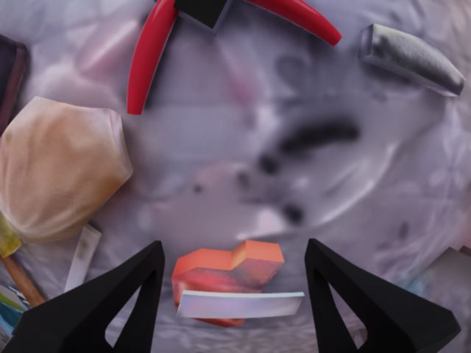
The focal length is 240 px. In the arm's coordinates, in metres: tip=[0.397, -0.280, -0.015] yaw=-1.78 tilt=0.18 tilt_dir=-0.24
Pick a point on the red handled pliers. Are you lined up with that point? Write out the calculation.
Red handled pliers: pixel (138, 75)
Spot straight below the gripper: (234, 239)
Error right in the picture: about -0.040 m
Error up in the picture: about 0.082 m
Picture right, in the arm's axes = (cos(yaw), sin(yaw)) = (cos(-1.78), sin(-1.78)) = (-0.208, -0.978)
Picture up, in the arm's axes = (-sin(yaw), cos(yaw)) = (0.978, -0.208)
Move = error right * picture right + error up * picture up = -0.040 * (-0.208, -0.978) + 0.082 * (0.978, -0.208) = (0.089, 0.022) m
New position = tip + move = (0.397, -0.280) + (0.089, 0.022) = (0.486, -0.258) m
Distance to move = sqrt(0.089^2 + 0.022^2) = 0.092 m
Lined up (within 0.02 m)? 0.092 >= 0.02, so no
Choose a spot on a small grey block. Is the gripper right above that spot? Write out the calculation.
Small grey block: pixel (401, 55)
Spot straight below the gripper: (234, 239)
Error right in the picture: about 0.079 m
Error up in the picture: about 0.098 m
Picture right, in the arm's axes = (cos(yaw), sin(yaw)) = (cos(-1.78), sin(-1.78)) = (-0.208, -0.978)
Picture up, in the arm's axes = (-sin(yaw), cos(yaw)) = (0.978, -0.208)
Move = error right * picture right + error up * picture up = 0.079 * (-0.208, -0.978) + 0.098 * (0.978, -0.208) = (0.079, -0.098) m
New position = tip + move = (0.397, -0.280) + (0.079, -0.098) = (0.476, -0.378) m
Distance to move = sqrt(0.079^2 + (-0.098)^2) = 0.126 m
Lined up (within 0.02 m)? 0.126 >= 0.02, so no
